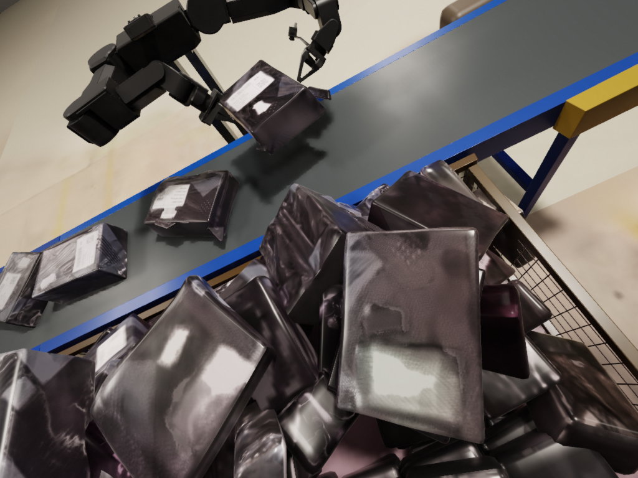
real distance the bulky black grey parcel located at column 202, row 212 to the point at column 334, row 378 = 28.9 inches
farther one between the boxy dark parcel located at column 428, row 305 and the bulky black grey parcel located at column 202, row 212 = the bulky black grey parcel
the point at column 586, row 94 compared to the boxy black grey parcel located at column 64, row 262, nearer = the point at column 586, row 94
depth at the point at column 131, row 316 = 39.4 inches
